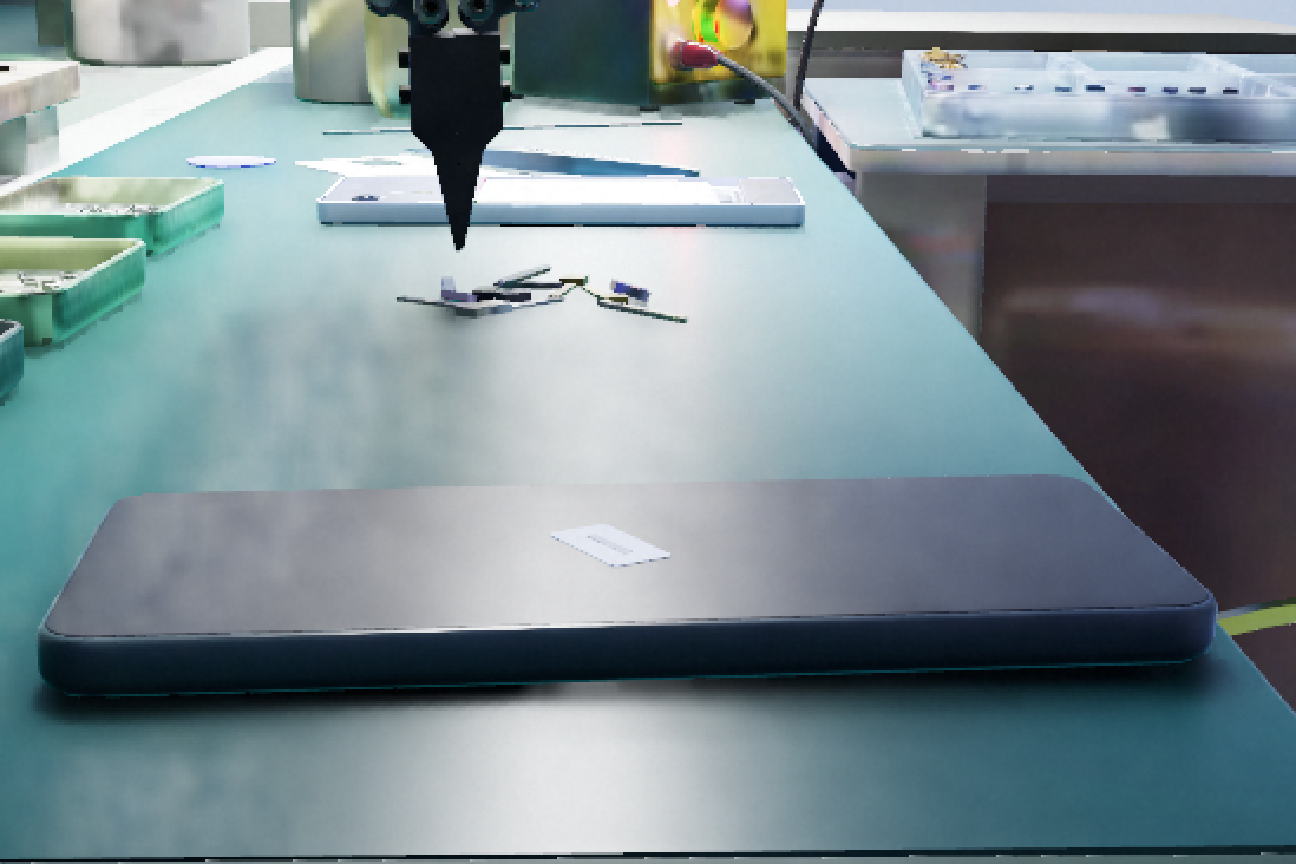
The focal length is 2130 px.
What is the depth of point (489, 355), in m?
0.513
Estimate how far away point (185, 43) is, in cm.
152.2
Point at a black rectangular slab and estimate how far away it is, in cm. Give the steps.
Position in the image: (260, 629)
Edges: (54, 597), (1177, 562)
Size in the image = √((1177 - 54)² + (597 - 562)²) = 1124 px
Actual size ≈ 16.3 cm
Depth = focal length × actual size / size in the image = 2130 × 16.3 / 1124 = 30.9 cm
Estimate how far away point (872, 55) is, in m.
2.038
